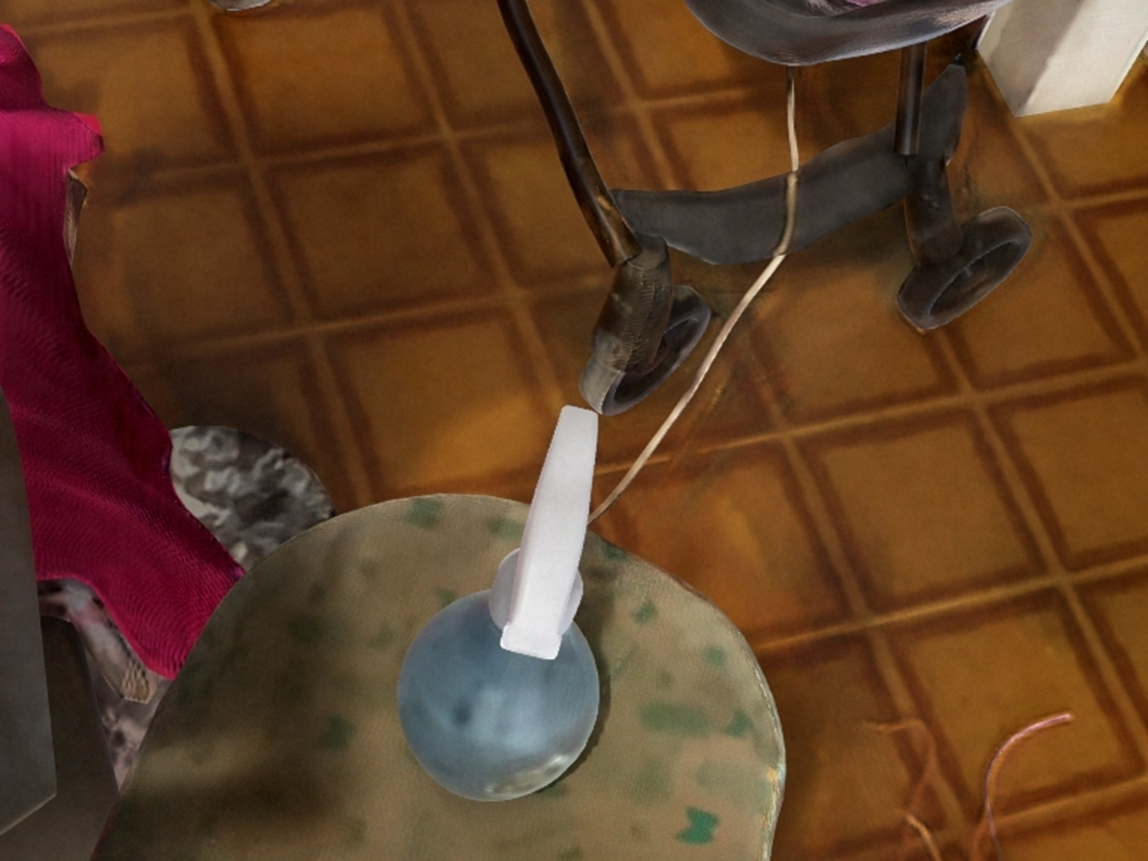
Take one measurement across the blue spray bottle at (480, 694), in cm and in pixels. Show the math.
True size ≈ 7.9 cm
Opposite edges: (402, 665), (588, 735)
Size in the image = √((588 - 402)² + (735 - 665)²) = 199 px
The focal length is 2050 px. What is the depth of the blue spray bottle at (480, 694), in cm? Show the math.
Depth = focal length · true size / size in the image = 2050 · 7.9 / 199 = 81.4 cm
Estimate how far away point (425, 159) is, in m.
2.03
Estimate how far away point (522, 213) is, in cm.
201.8
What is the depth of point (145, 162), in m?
1.97
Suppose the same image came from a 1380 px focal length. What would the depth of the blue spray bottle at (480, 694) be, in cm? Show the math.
Depth = focal length · true size / size in the image = 1380 · 7.9 / 199 = 54.8 cm
